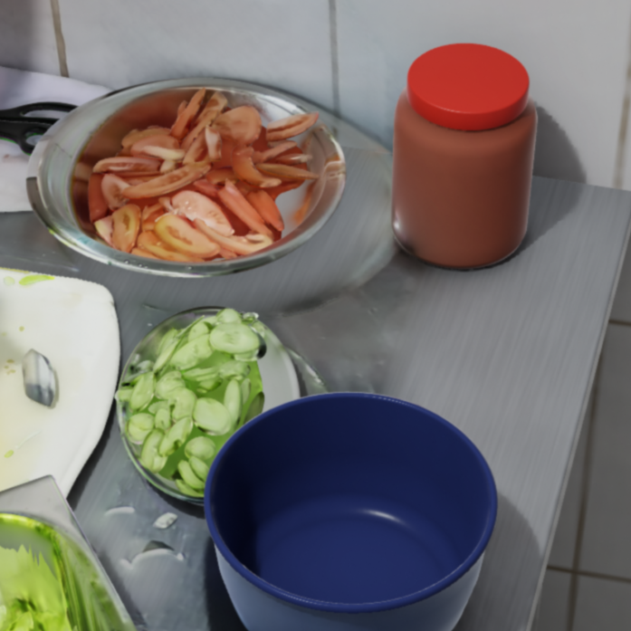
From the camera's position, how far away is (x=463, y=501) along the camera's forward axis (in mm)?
1317

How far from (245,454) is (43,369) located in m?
0.221

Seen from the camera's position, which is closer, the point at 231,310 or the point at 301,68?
the point at 231,310

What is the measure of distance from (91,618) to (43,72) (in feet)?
2.255

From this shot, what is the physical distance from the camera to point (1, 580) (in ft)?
4.120

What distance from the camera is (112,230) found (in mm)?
1575

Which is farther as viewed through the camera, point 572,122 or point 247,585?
point 572,122

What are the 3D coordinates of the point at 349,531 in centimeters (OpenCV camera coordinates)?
(2.4, 15.4, 136.4)

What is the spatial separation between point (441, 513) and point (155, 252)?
35.8 cm

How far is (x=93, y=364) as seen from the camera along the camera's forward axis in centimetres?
148.4

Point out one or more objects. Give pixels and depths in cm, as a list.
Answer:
- cucumber slice [243,344]: 140.0 cm
- reddish-brown jar [463,198]: 152.5 cm
- onion wedge [38,364]: 145.9 cm
- dark blue round container [327,507]: 137.2 cm
- rectangular steel tray [99,629]: 119.8 cm
- black handled scissors [11,122]: 170.4 cm

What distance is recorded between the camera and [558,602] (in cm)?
204.4

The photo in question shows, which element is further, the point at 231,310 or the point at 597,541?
the point at 597,541

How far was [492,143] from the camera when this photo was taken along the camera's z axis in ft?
4.909

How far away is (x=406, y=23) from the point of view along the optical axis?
5.298 feet

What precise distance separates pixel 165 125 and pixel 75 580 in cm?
57.6

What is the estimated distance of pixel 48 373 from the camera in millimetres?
1454

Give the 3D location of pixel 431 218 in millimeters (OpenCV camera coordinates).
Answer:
(93, -78, 1548)
